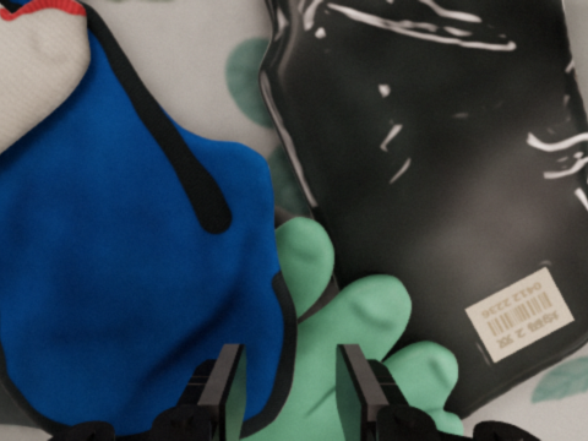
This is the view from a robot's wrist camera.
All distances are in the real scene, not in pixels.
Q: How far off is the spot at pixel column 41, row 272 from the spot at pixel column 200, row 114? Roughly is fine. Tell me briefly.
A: Straight line: 8 cm.
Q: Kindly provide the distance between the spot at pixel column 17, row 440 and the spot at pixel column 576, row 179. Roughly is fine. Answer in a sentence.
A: The distance is about 25 cm.
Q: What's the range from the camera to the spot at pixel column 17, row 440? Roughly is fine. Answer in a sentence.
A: It's roughly 15 cm from the lens.
